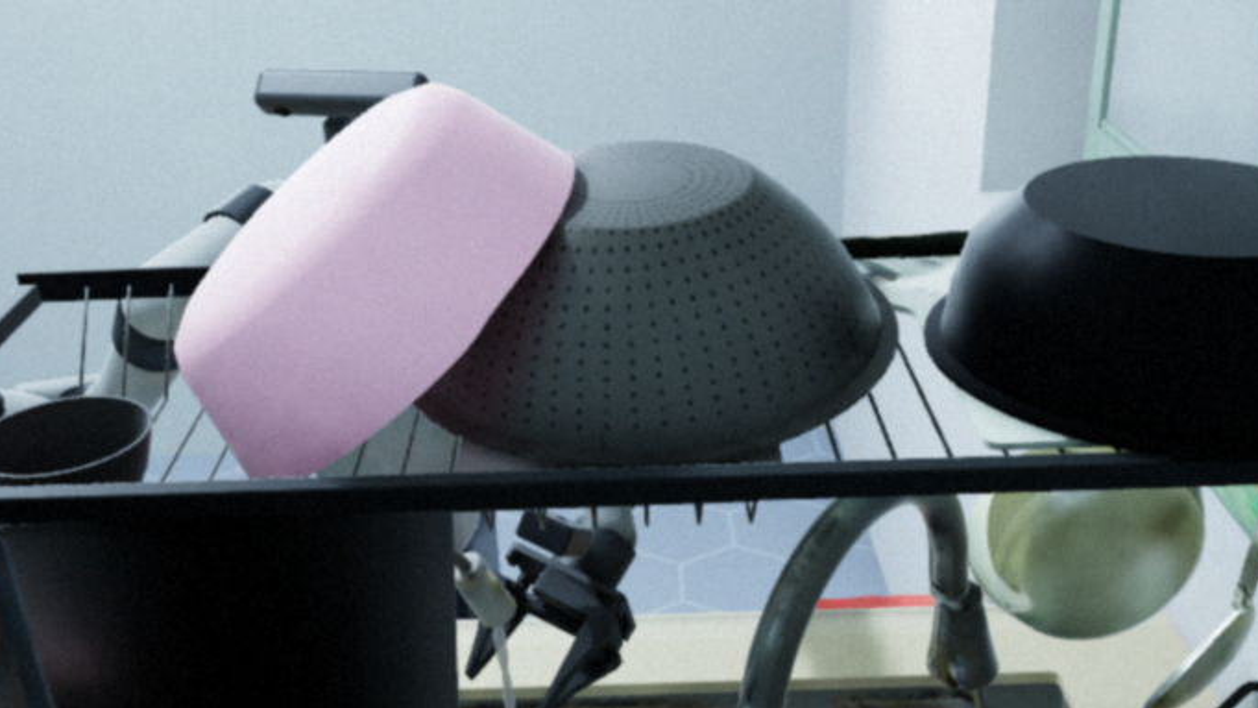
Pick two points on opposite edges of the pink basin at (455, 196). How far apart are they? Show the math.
Physical size ≈ 20.3 cm
Edge pixels: (215, 426), (517, 124)
Size in the image = sqrt((517 - 215)^2 + (426 - 124)^2) = 427 px
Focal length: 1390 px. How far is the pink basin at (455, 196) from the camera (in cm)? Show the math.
Depth = focal length * physical size / size in the image = 1390 * 20.3 / 427 = 66.1 cm
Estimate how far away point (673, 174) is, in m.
0.692
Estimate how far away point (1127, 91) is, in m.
1.797
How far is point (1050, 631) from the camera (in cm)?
95.1
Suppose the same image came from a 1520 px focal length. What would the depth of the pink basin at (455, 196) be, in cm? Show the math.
Depth = focal length * physical size / size in the image = 1520 * 20.3 / 427 = 72.3 cm
